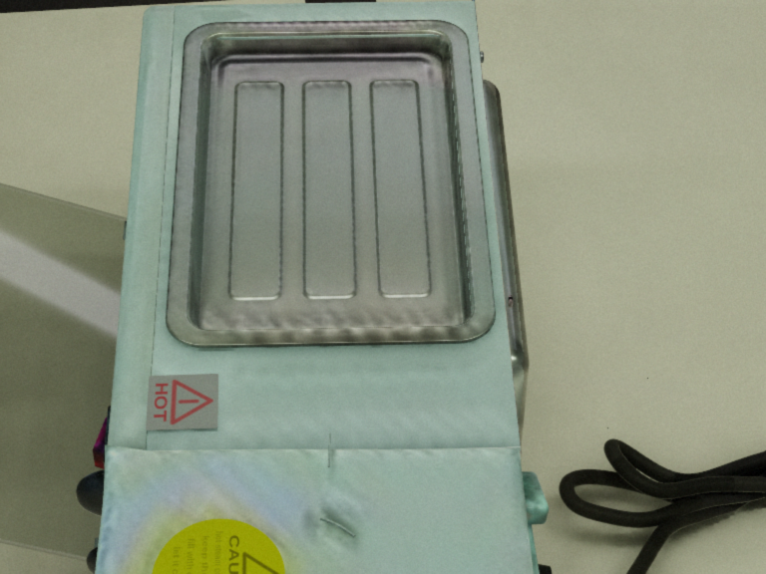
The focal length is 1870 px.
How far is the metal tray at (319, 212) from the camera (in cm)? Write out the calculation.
True size ~ 15.0 cm
Edge pixels: (174, 185), (482, 181)
Size in pixels = sqrt((482 - 174)**2 + (185 - 181)**2) = 308 px
Depth = focal length * true size / size in pixels = 1870 * 15.0 / 308 = 91.1 cm
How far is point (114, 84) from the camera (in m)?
1.274
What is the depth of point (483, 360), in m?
0.836
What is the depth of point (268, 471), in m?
0.783
